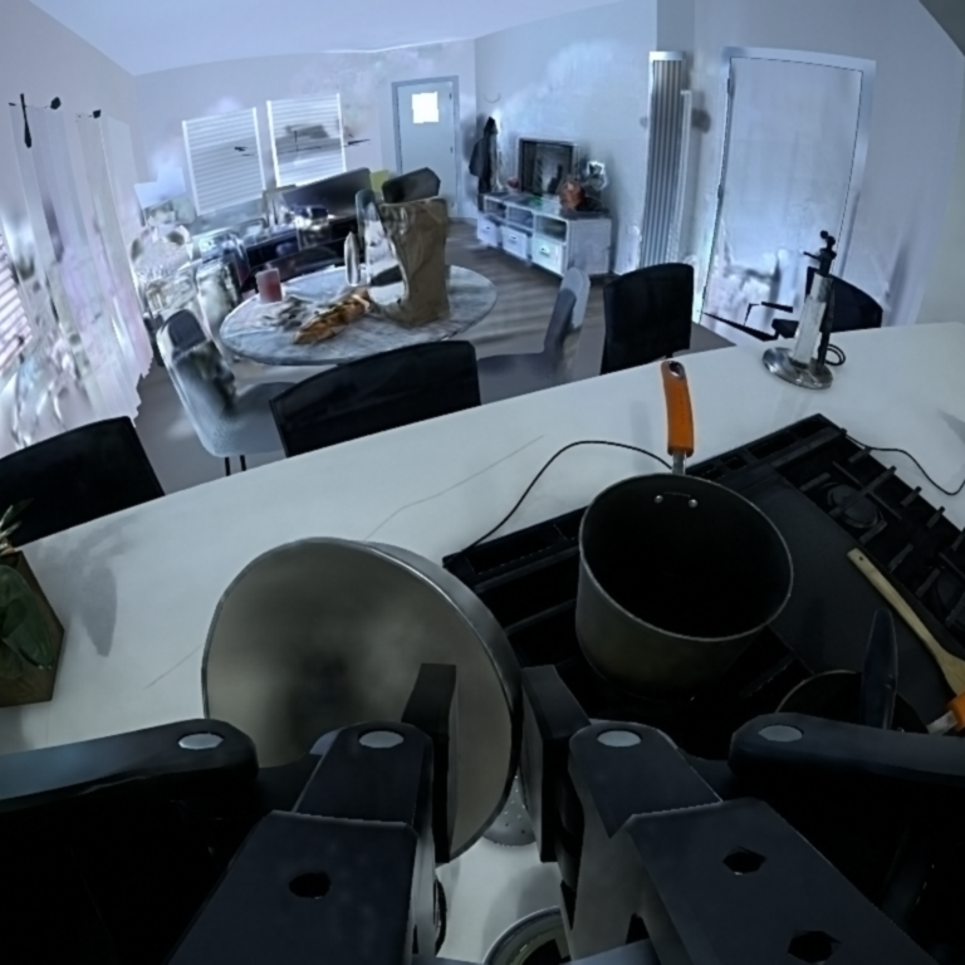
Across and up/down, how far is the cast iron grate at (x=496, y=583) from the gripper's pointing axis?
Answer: 25 millimeters to the right, 32 millimeters down.
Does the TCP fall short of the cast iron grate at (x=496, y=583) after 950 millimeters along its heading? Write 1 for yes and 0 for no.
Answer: 0
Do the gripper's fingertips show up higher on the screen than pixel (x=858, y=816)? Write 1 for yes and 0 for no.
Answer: 1.
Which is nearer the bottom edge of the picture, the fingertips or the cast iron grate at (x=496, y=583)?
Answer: The fingertips.
